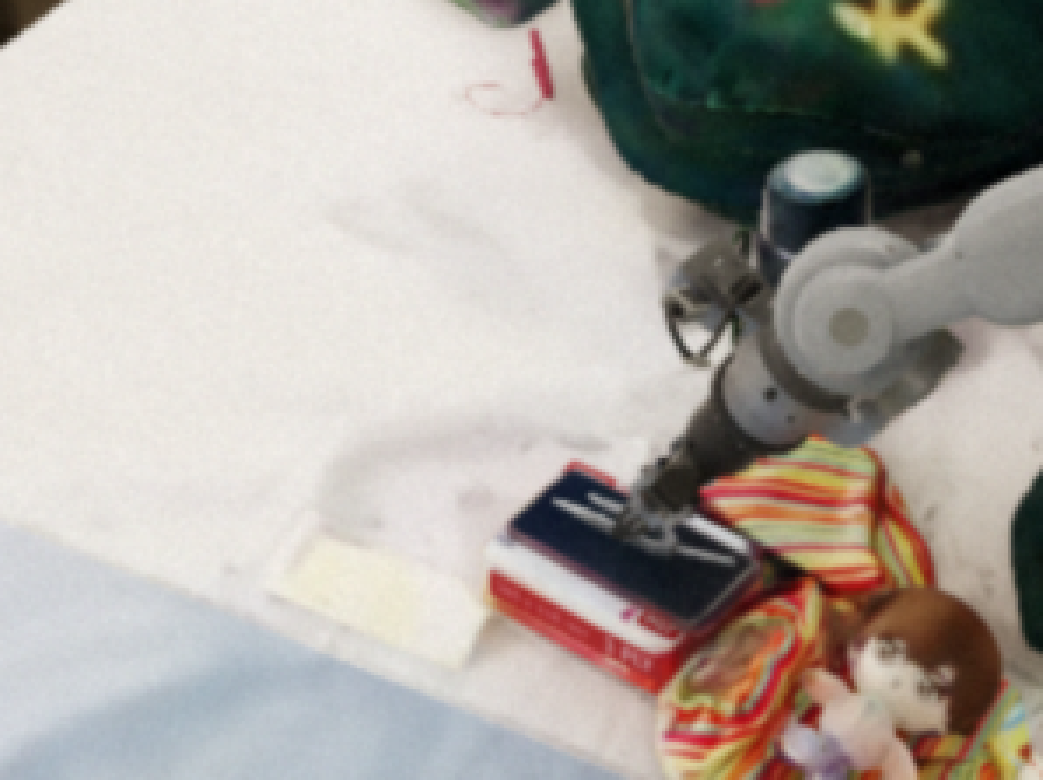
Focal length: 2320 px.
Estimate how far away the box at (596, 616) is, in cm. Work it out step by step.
Actual size ≈ 16.0 cm
Opposite edges: (479, 567), (692, 657)
Apparent size = √((692 − 479)² + (657 − 567)²) = 231 px
Distance = focal length × actual size ÷ apparent size = 2320 × 16.0 ÷ 231 = 160.7 cm
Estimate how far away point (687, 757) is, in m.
1.455
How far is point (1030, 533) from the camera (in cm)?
160.2
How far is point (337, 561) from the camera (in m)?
1.595
